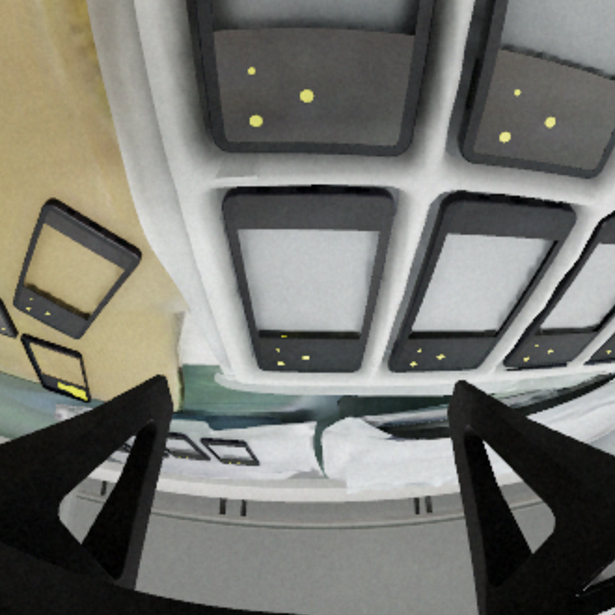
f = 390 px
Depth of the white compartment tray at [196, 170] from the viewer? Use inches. around 5.4 inches
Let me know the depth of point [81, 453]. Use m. around 0.067 metres
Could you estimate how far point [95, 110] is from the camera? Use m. around 0.151 metres
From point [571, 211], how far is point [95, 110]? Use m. around 0.238 metres
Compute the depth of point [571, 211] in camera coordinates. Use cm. around 15.2 centimetres
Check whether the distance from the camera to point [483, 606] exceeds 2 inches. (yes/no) yes
